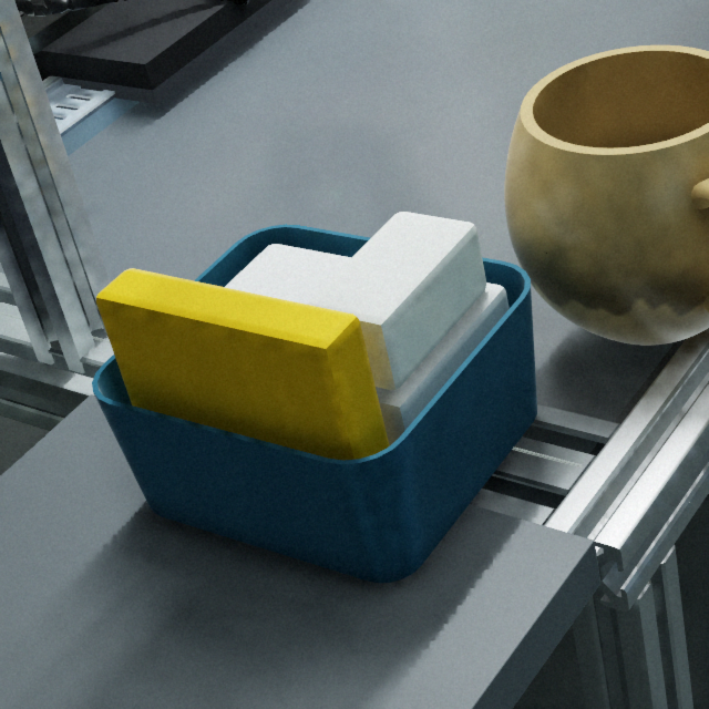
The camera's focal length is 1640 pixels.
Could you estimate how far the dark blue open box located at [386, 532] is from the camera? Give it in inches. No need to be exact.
roughly 21 in

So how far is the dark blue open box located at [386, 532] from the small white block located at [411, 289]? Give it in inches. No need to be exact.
roughly 3 in

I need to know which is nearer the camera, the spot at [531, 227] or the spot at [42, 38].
the spot at [531, 227]

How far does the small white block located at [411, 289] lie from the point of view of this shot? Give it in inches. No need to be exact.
roughly 21 in

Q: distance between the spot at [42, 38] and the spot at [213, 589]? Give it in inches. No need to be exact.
roughly 18 in

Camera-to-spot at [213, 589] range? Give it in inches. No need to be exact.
roughly 22 in

